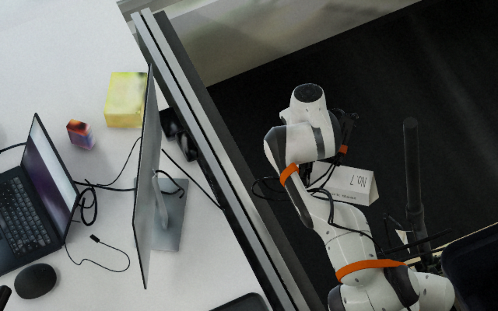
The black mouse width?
Around 12 cm
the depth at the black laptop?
Around 506 cm
